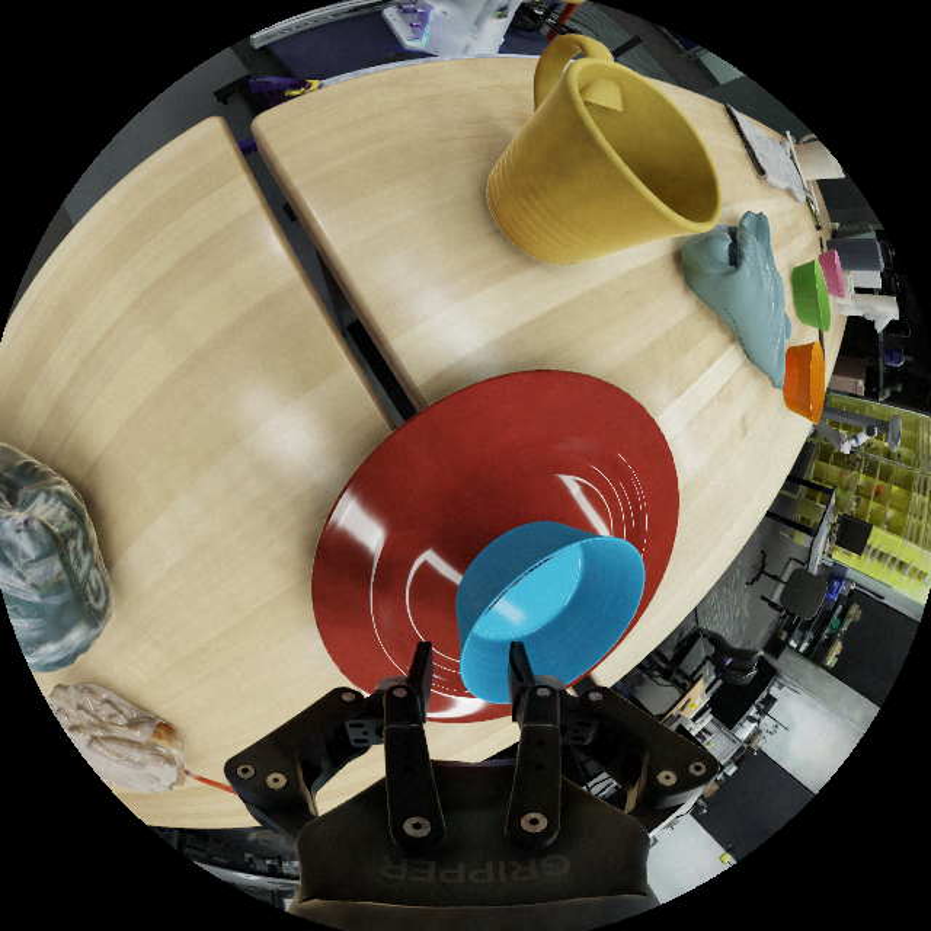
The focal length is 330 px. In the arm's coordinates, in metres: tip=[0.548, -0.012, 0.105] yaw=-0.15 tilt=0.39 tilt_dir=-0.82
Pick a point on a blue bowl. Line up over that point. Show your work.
Blue bowl: at (579, 598)
Spot straight below the gripper: (463, 642)
Offset right in the image ≈ 0.095 m
Offset up in the image ≈ -0.020 m, ignoring height (the point only appears above the landing spot because of the viewpoint)
Image right, in the arm's axes = (cos(yaw), sin(yaw)) = (cos(-0.15), sin(-0.15)) = (0.989, -0.149)
Image up, in the arm's axes = (-sin(yaw), cos(yaw)) = (0.149, 0.989)
Move = offset right × image right + offset up × image up = 0.095 × (0.989, -0.149) + (-0.020) × (0.149, 0.989) = (0.091, -0.034) m
Goal = tip + move = (0.548, -0.012) + (0.091, -0.034) = (0.639, -0.046) m
Length of the move = √(0.091² + (-0.034)²) = 0.097 m
Lined up already (within 0.02 m)? 0.097 ≥ 0.02, so no
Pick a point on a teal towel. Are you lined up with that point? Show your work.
Teal towel: at (746, 274)
Spot straight below the gripper: (463, 642)
Offset right in the image ≈ 0.212 m
Offset up in the image ≈ 0.221 m
Image right, in the arm's axes = (cos(yaw), sin(yaw)) = (cos(-0.15), sin(-0.15)) = (0.989, -0.149)
Image up, in the arm's axes = (-sin(yaw), cos(yaw)) = (0.149, 0.989)
Move = offset right × image right + offset up × image up = 0.212 × (0.989, -0.149) + 0.221 × (0.149, 0.989) = (0.243, 0.187) m
Goal = tip + move = (0.548, -0.012) + (0.243, 0.187) = (0.791, 0.175) m
Length of the move = √(0.243² + 0.187²) = 0.307 m
Lined up (within 0.02 m)? 0.307 ≥ 0.02, so no
